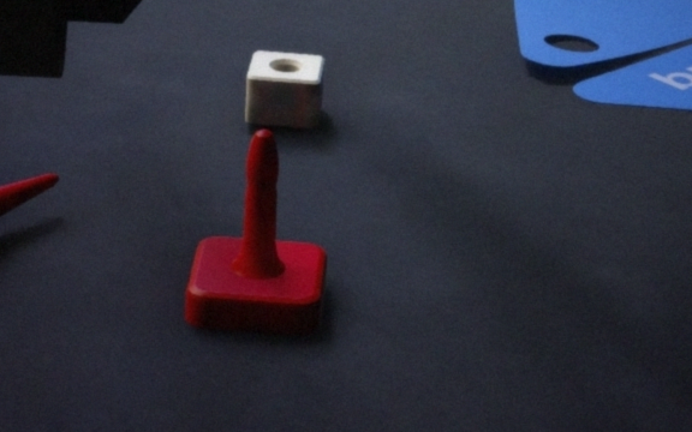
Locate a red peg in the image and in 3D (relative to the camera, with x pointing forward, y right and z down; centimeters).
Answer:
[281,301], at (38.8, -1.2, 1.6)

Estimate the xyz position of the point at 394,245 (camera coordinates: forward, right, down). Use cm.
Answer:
(42.8, 1.0, 0.6)

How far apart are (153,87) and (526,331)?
0.136m

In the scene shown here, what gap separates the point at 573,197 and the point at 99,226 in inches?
4.08

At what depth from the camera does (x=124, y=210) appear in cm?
43.5

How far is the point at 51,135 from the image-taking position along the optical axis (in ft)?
1.531

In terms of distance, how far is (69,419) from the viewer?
361mm

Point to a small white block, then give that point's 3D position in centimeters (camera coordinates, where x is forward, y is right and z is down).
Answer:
(298, 97), at (47.1, -1.1, -2.7)

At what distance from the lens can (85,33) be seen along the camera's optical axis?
523mm

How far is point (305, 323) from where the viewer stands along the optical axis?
38.9cm

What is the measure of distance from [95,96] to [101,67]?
0.058 ft

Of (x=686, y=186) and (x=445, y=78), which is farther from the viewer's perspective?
(x=445, y=78)

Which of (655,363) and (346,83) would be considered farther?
(346,83)

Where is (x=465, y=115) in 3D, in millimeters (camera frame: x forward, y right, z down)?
(490, 28, -24)

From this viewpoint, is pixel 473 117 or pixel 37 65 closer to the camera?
pixel 37 65

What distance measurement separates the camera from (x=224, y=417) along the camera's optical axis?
365mm

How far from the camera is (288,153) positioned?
0.466 metres

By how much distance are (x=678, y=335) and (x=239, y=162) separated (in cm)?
11.1

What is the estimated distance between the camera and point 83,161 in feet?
1.494
